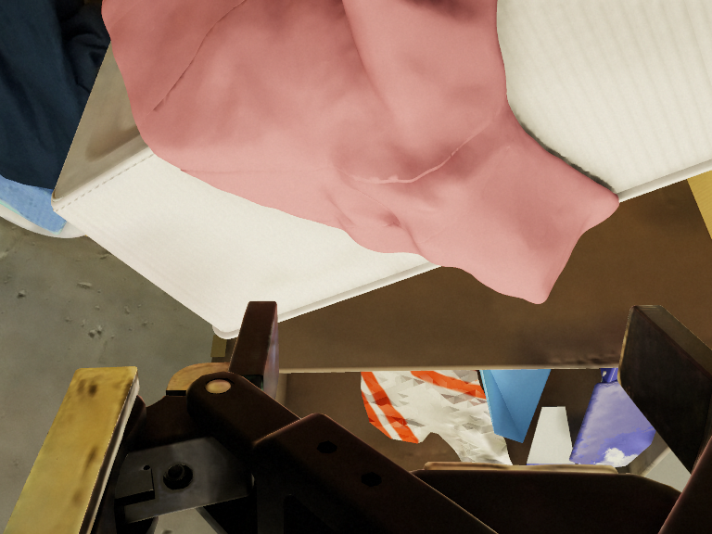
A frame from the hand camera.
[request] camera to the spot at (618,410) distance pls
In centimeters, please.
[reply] 66.6 centimeters, roughly.
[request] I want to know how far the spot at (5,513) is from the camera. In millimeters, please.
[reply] 645 millimeters from the camera.
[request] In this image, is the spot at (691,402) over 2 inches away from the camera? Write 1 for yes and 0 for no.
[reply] 1
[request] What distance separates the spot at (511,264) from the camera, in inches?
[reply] 12.6 inches from the camera.
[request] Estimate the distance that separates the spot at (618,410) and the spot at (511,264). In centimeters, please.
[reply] I'd say 42.0 centimeters.
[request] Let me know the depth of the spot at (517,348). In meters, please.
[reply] Depth: 0.576 meters.
